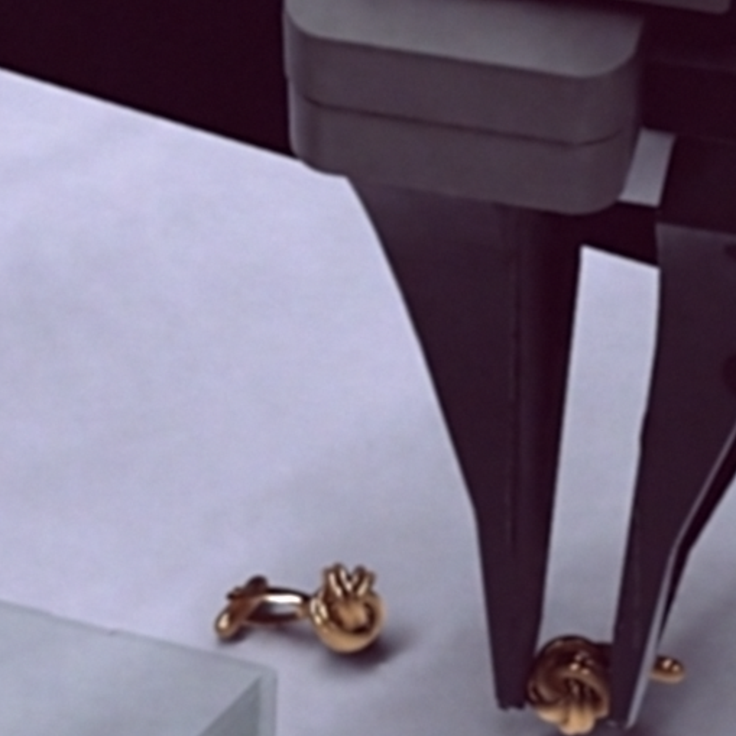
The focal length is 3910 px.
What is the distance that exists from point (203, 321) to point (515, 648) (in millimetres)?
178

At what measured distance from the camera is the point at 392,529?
66.8 cm

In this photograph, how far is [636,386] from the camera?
72.2 cm

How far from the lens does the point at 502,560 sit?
0.571 metres

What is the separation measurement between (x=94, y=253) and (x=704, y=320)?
261 mm

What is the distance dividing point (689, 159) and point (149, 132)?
1.116 feet

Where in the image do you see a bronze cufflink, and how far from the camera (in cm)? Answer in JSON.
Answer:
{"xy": [584, 687], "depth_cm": 58.9}

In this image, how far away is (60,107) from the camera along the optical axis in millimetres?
842

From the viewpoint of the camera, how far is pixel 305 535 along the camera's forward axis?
2.181 ft

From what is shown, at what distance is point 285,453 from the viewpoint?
2.274 ft

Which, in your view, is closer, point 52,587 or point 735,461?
point 735,461

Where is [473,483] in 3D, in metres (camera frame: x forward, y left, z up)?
(0.563, -0.015, -0.017)

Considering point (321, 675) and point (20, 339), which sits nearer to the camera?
point (321, 675)

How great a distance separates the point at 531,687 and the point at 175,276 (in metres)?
0.190

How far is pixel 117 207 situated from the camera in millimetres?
793

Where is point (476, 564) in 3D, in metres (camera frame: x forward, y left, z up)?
(0.657, -0.018, -0.033)

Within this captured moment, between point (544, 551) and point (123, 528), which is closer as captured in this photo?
point (544, 551)

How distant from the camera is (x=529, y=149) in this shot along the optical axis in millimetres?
457
